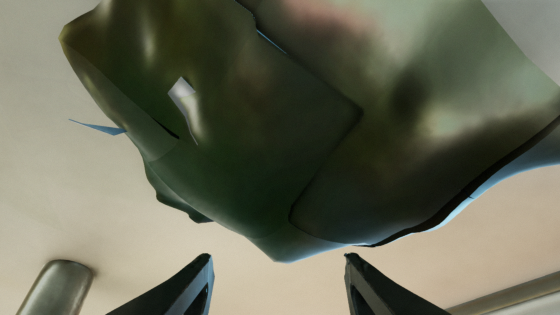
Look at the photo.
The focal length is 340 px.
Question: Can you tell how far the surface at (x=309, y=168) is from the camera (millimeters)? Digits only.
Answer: 214

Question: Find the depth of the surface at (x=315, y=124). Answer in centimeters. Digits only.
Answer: 19.9

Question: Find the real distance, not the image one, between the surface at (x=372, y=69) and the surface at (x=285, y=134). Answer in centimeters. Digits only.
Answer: 6.0

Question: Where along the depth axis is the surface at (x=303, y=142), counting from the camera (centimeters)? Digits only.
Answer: 20.4

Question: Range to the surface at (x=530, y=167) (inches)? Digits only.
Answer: 8.8

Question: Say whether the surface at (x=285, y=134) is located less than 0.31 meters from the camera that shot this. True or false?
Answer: true

